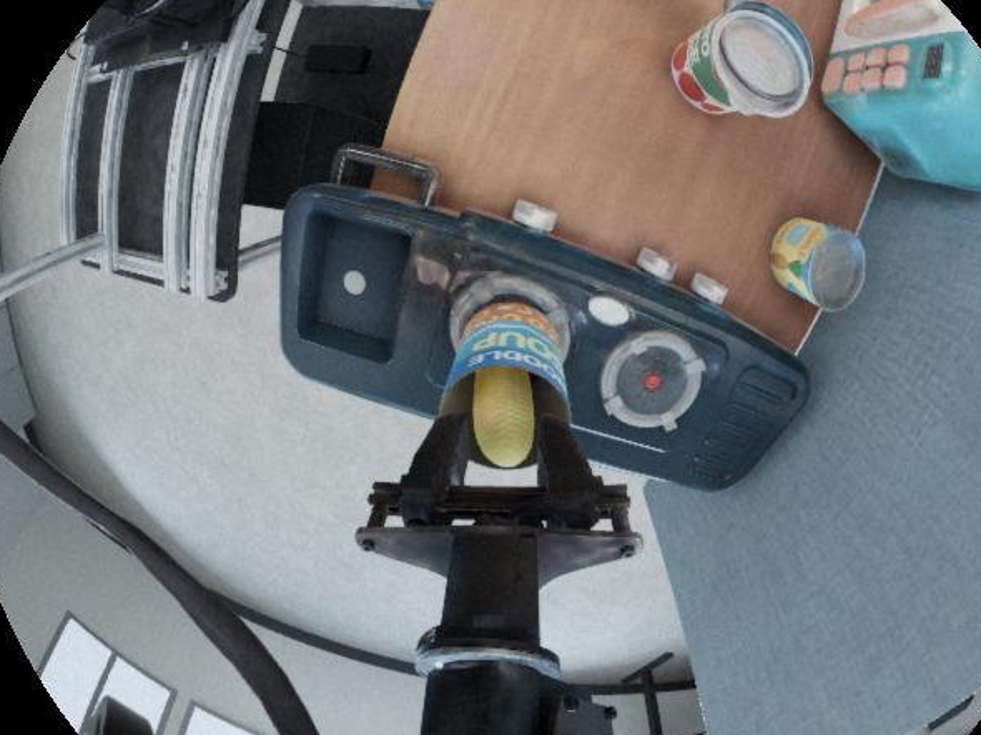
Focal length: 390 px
> Does the hand's line of travel pass the dark blue toy stove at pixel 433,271 at a distance of 40mm or less?
no
> Calculate the tool-frame translation, excluding approach, that aligns the gripper with the pale yellow corn.
Approximately 6mm right and 0mm up.
> How should the jaws travel relative to themselves to get to pixel 744,591?
215mm right, 204mm down and 10mm forward from the fingertips.
> Sideways and up-down adjustment to point the claw at pixel 491,57?
The offset is 12mm left and 196mm up.
